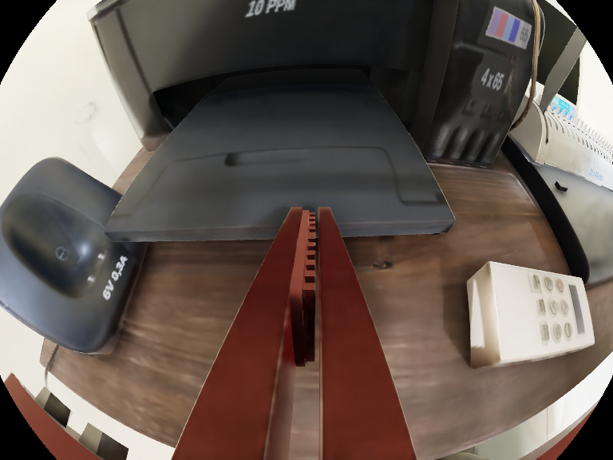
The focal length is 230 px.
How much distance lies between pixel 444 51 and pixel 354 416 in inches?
7.47

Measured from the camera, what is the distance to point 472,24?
7.7 centimetres

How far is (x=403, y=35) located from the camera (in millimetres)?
123

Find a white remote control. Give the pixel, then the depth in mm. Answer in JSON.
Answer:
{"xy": [512, 322], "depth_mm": 72}

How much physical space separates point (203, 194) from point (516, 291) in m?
0.160

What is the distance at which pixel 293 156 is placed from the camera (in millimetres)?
112

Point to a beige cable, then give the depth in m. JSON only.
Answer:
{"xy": [531, 98], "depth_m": 0.098}

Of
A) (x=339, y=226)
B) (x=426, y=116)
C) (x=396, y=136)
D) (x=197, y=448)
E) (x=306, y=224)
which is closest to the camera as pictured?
(x=197, y=448)

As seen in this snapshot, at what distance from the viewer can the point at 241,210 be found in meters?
0.092

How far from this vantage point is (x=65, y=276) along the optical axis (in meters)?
0.084

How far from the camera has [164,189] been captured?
0.104 meters

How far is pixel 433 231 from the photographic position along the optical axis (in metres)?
0.089

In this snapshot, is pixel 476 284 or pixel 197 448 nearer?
pixel 197 448

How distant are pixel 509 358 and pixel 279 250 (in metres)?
0.108

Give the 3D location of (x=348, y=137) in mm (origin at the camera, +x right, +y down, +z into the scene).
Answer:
(23, -52, 122)

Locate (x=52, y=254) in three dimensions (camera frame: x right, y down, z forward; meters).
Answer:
(-0.161, 0.015, 0.084)

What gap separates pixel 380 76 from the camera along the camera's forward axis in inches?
8.79

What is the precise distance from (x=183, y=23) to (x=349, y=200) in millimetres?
185

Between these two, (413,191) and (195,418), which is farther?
(413,191)
